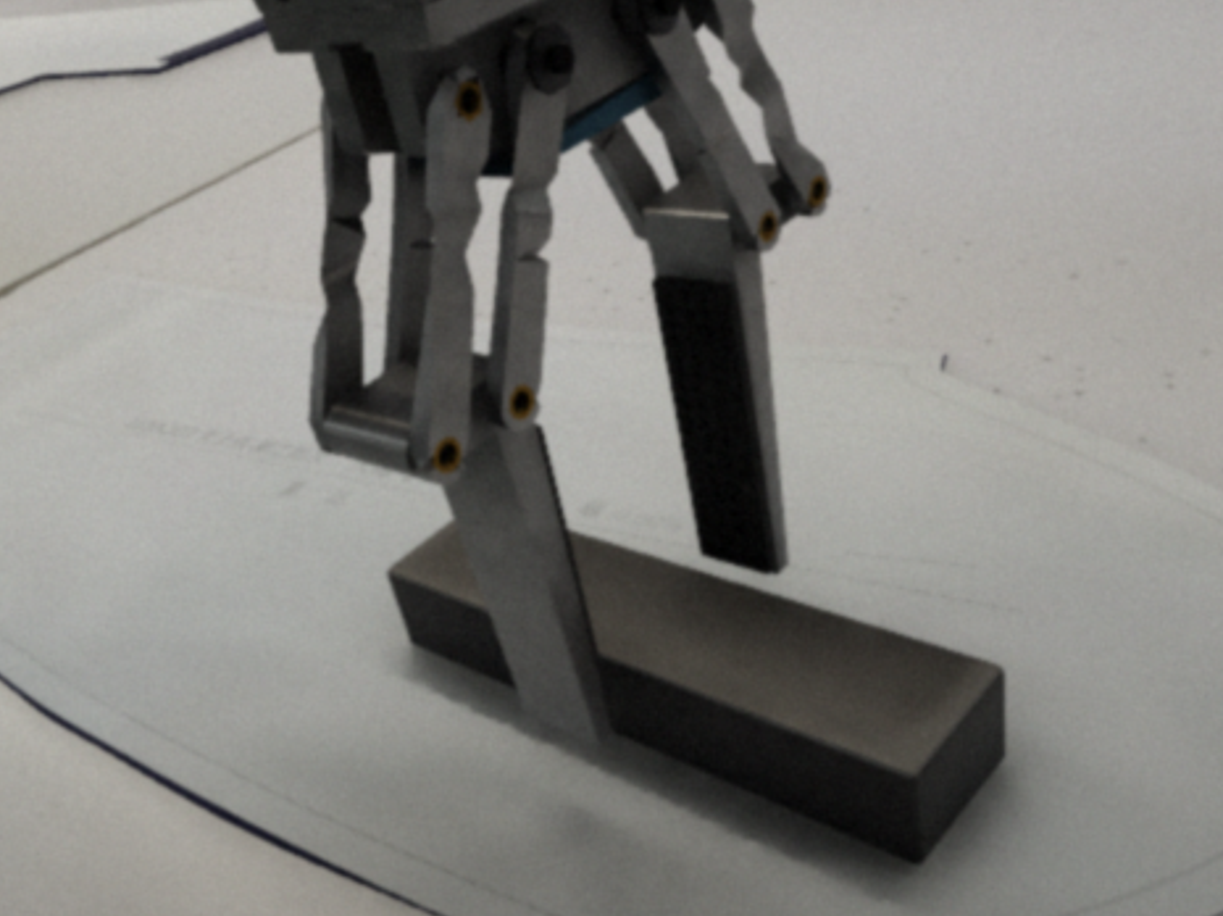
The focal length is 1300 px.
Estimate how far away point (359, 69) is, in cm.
20.6
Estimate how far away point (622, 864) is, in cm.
27.3
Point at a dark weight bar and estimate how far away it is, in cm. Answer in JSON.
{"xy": [835, 701], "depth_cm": 26.0}
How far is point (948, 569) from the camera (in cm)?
32.6
